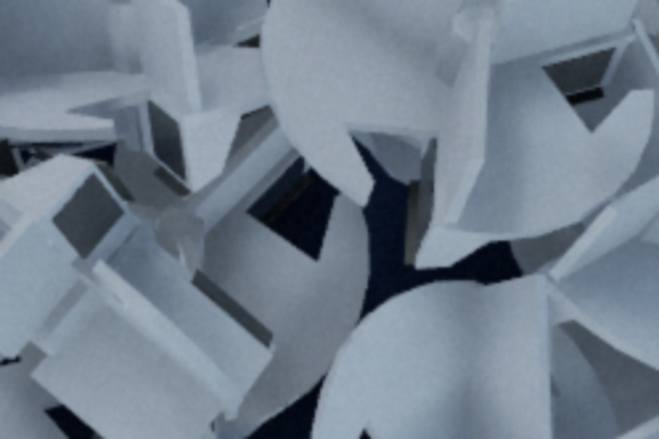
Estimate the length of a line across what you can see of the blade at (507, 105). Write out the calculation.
Actual size: about 4.2 cm
Opposite edges: (260, 56), (650, 134)
Size in pixels = sqrt((650 - 260)^2 + (134 - 56)^2) = 398 px
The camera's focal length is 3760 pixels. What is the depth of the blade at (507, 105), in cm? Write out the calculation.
Distance = focal length * actual size / size in pixels = 3760 * 4.2 / 398 = 39.7 cm
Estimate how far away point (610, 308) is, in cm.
39.2
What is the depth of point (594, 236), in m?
0.386
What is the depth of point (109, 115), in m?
0.409
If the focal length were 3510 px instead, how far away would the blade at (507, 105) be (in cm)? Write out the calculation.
Distance = focal length * actual size / size in pixels = 3510 * 4.2 / 398 = 37.0 cm
